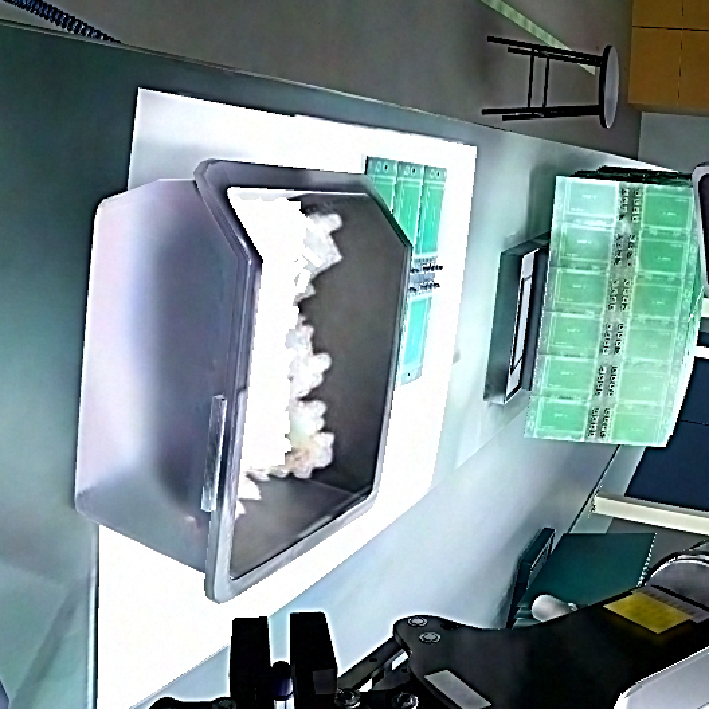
The small rectangular box located at (517, 286) is how far from the camera? [millimeters]
Answer: 778
How far is the point at (388, 257) from the small rectangular box located at (517, 286)? [millimeters]
Answer: 429
The point at (339, 231): how much farther than the point at (279, 548)? [millimeters]
Answer: 56
The point at (173, 433) — depth? [millimeters]
Answer: 290
Less than 500 millimetres from the camera: is that where the pale green rectangular slab located at (599, 262) is?
Answer: no
depth from camera for the point at (254, 321)
[millimeters]
Answer: 268
